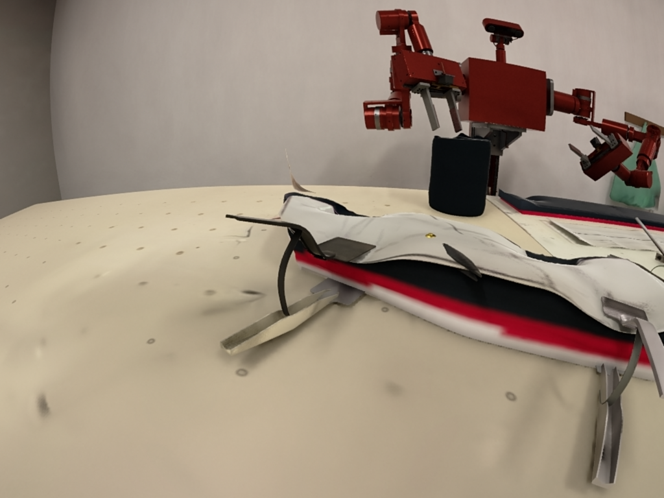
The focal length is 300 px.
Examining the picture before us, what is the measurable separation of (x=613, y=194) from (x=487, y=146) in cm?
159.9

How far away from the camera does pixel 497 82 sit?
788mm

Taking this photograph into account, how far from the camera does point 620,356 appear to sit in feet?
0.52

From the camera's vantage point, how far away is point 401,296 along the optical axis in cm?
28.4

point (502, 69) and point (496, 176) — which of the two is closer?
point (502, 69)

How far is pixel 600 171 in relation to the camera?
59.5 centimetres

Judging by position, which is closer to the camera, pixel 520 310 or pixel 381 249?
pixel 520 310

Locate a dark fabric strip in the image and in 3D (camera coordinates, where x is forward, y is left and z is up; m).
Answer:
[613, 213], at (0.588, -0.820, 0.103)

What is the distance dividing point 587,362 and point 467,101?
37.04 inches

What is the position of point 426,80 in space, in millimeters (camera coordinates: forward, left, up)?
(535, -198, 353)

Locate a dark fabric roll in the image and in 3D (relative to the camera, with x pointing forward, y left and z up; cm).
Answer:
(446, 190), at (58.4, -23.9, 12.3)

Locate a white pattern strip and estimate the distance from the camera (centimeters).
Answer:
(610,238), 47.5 centimeters

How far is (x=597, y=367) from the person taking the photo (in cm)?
17.3

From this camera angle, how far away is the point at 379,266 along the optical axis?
287mm

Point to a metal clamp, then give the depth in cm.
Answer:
(268, 323), 25.3 cm

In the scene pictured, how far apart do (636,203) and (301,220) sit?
86.40 inches

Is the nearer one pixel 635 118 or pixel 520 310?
pixel 520 310

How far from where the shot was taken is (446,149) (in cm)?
55.7

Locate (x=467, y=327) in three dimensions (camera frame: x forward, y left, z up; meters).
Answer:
(0.240, -0.121, -0.069)

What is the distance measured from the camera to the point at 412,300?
0.905ft

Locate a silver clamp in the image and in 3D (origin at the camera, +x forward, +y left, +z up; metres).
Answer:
[646,334], at (0.101, -0.188, -0.051)

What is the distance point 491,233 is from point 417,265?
133mm
